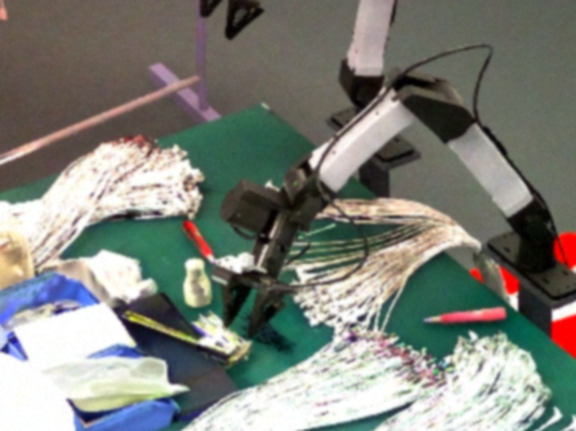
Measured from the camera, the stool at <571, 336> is 3.54 meters away.
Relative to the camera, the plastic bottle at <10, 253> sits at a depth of 3.13 meters.
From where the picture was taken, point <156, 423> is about 2.93 meters away.
